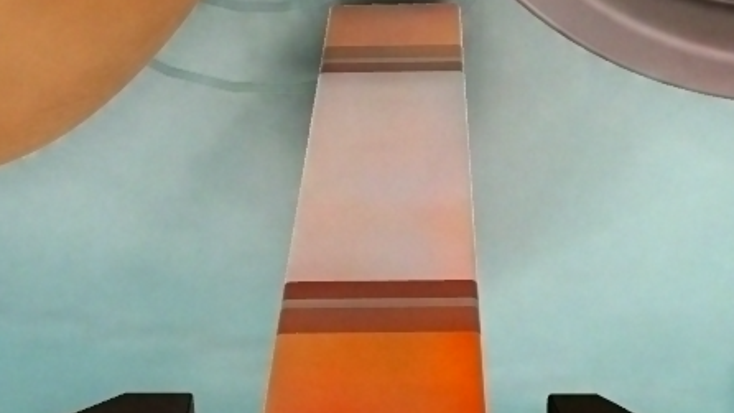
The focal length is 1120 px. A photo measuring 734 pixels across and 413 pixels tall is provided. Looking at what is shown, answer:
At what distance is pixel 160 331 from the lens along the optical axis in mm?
167

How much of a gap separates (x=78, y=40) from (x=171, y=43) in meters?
0.040

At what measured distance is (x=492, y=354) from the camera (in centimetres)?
16.8

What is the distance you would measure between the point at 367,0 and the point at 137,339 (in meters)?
0.063

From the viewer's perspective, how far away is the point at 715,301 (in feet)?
0.528

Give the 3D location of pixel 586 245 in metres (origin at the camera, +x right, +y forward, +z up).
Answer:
(0.031, 0.156, -0.006)

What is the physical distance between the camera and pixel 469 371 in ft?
0.267

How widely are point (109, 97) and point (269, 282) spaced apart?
0.166 ft

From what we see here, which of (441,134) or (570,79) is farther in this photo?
(570,79)

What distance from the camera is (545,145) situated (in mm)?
147

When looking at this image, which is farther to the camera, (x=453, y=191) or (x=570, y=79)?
(x=570, y=79)

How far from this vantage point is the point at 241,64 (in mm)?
144

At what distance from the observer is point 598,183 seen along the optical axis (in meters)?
0.150

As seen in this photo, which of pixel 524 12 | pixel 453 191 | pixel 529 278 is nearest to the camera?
pixel 453 191

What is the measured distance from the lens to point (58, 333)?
0.166m

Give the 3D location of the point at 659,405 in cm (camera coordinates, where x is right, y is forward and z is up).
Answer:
(4.5, 17.0, -3.1)

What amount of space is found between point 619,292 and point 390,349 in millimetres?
84

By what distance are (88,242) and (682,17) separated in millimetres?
102

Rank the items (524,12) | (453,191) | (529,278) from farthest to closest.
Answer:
(529,278), (524,12), (453,191)

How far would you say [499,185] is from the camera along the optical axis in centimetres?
15.1

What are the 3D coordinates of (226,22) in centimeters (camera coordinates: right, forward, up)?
(-1.7, 14.1, 2.3)
